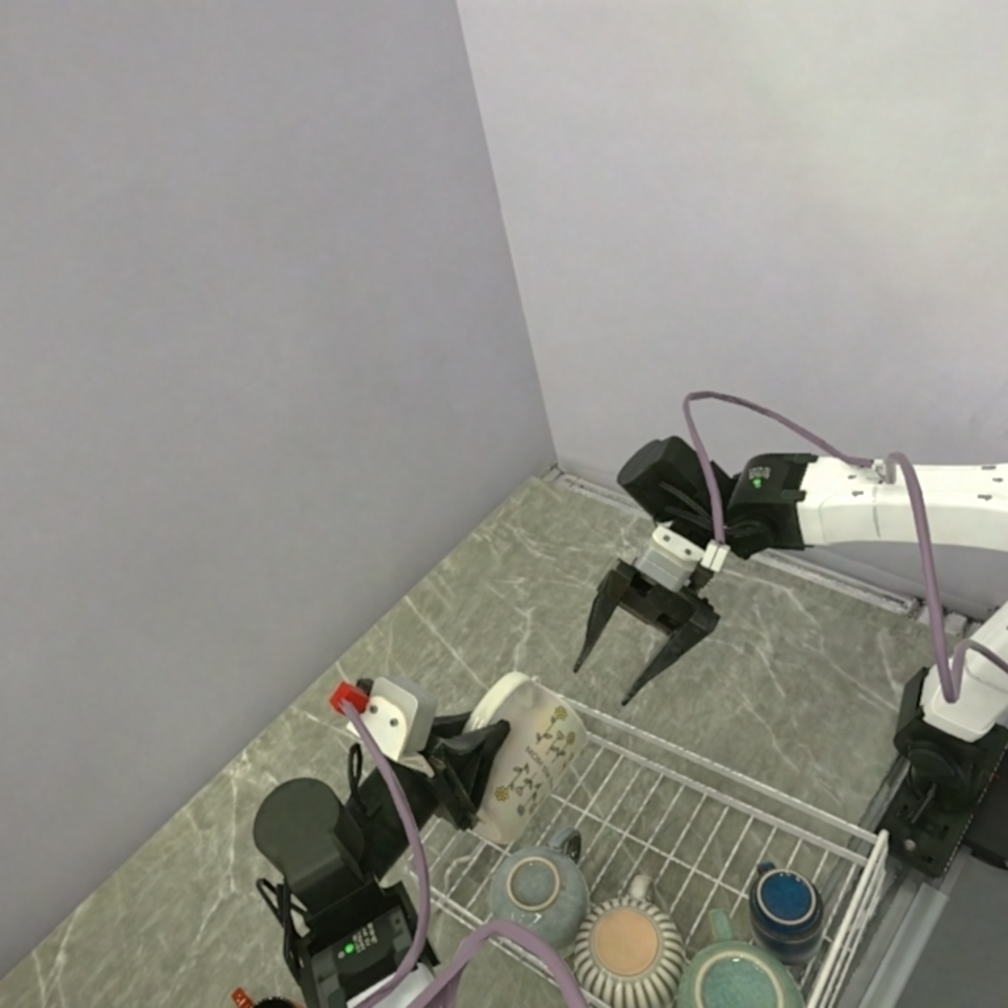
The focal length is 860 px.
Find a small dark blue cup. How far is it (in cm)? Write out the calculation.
Pixel: (794, 907)
Opposite edges: (749, 913), (824, 913)
Size in pixels = 824 - 749 = 75 px
Physical size ≈ 6.5 cm
Depth = focal length × physical size / size in pixels = 860 × 6.5 / 75 = 74.5 cm
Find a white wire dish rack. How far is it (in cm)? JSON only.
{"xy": [689, 782], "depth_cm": 95.3}
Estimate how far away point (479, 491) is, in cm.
141.5
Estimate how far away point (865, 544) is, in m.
1.199
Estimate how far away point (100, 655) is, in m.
0.996
